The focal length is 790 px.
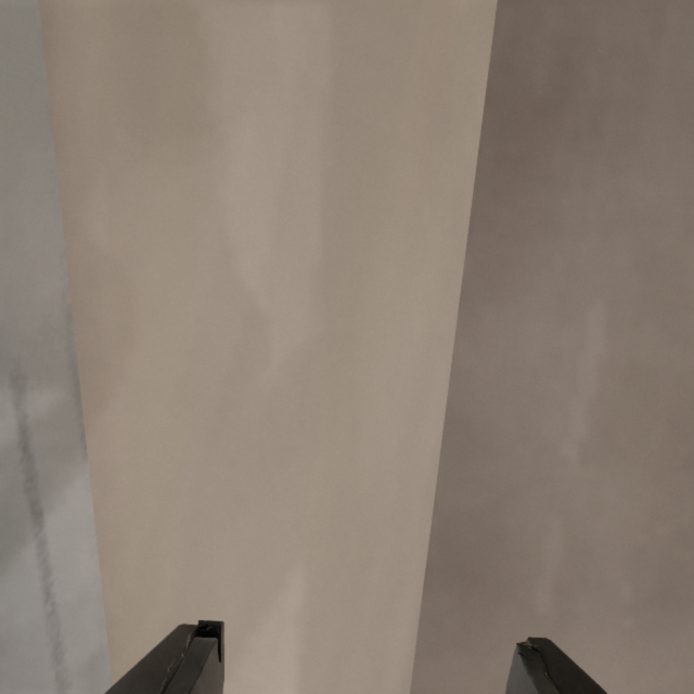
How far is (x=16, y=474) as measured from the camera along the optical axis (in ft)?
0.31

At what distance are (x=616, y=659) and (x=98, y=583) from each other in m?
0.47

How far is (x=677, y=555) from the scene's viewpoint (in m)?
0.47

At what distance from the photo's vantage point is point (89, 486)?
0.11 m

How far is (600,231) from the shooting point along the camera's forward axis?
0.42 metres

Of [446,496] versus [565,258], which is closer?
[565,258]

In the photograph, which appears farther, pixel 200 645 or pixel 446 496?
pixel 446 496

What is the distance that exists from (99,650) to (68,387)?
0.05m

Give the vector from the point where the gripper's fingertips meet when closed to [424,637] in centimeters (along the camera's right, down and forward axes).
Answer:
(5.2, 16.2, 45.6)

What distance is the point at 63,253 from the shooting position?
95 mm

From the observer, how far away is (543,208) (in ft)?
1.38

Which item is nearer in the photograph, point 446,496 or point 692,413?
point 692,413

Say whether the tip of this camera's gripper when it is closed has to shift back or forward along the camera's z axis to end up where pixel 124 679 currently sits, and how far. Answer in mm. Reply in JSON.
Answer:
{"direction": "back", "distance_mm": 17}

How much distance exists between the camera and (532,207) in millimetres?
423

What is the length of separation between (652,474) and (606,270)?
0.12 meters

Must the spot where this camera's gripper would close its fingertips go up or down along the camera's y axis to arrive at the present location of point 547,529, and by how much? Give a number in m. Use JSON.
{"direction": "down", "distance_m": 0.074}

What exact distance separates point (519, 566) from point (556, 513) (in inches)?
1.87

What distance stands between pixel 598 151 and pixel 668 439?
166 mm

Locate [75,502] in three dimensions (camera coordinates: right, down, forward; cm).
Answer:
(-3.7, 2.1, 10.8)

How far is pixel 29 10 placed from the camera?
8.3 centimetres

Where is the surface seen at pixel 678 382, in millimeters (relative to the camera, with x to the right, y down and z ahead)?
(181, 19, 432)

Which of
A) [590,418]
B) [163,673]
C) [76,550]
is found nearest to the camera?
[163,673]

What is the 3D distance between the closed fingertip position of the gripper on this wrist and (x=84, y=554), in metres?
0.04

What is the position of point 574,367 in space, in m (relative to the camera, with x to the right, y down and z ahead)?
(0.128, 0.011, 0.447)

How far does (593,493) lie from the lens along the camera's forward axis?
47.2 cm

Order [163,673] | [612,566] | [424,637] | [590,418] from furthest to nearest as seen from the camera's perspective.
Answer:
[424,637] → [612,566] → [590,418] → [163,673]

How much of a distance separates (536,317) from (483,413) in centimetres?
6.9
